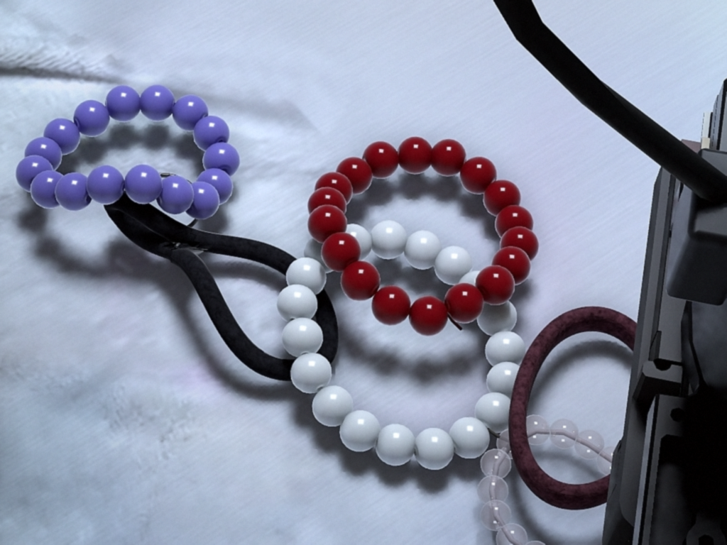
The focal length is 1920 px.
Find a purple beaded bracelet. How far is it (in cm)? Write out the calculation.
Pixel: (30, 179)
Edges: (29, 142), (239, 155)
Size in pixels = √((239 − 29)² + (155 − 142)²) = 210 px
True size ≈ 5.6 cm
Distance = focal length × true size / size in pixels = 1920 × 5.6 / 210 = 51.2 cm
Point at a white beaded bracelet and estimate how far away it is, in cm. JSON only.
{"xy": [300, 275], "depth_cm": 48.5}
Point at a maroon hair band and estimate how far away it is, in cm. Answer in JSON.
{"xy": [596, 497], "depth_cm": 45.5}
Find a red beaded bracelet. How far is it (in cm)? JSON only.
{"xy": [509, 257], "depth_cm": 48.7}
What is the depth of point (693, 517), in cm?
28.6
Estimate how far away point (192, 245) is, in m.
0.500
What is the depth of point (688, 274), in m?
0.273
